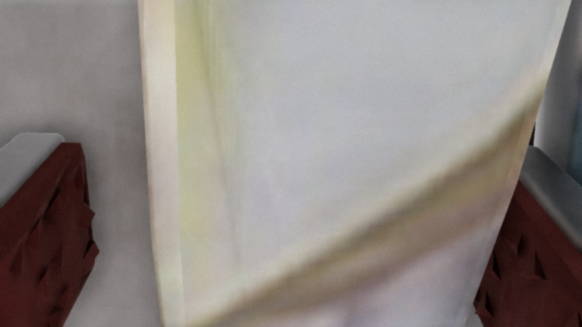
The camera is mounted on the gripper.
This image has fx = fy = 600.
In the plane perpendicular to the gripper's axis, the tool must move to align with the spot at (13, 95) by 0.04 metres to the left and 0.01 metres up.
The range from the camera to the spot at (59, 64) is 0.08 metres.
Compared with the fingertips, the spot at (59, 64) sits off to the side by 0.03 metres to the left.
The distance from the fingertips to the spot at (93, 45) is 0.03 metres.
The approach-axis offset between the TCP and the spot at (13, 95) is 0.01 metres.
